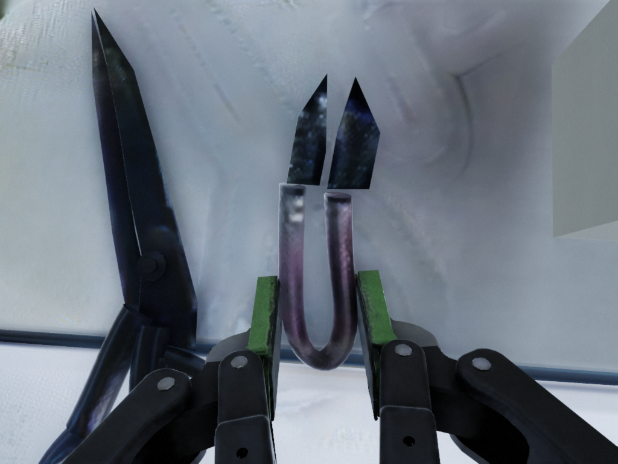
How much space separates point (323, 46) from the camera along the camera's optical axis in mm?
194

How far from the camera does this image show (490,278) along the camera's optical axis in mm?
177

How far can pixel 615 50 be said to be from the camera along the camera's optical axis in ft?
0.470

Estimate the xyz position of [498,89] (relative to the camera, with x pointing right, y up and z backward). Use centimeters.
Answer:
(8.2, 6.2, -18.9)

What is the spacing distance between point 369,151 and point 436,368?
6.6 centimetres

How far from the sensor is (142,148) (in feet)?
0.596

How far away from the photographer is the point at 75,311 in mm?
181

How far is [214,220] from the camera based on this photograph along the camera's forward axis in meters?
0.185

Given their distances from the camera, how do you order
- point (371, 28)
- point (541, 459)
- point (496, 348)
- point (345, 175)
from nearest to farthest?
point (541, 459)
point (345, 175)
point (496, 348)
point (371, 28)

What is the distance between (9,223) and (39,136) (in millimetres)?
40

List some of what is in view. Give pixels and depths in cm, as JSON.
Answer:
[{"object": "black scissors", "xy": [154, 304], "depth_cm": 17.2}]

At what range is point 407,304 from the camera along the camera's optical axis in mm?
177

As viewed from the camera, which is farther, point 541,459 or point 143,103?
point 143,103

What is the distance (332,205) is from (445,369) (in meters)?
0.059

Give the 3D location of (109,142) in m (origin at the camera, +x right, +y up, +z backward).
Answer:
(-0.085, 0.038, -0.186)

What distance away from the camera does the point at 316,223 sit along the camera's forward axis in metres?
0.183

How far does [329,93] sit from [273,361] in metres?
0.120

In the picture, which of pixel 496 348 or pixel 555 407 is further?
pixel 496 348
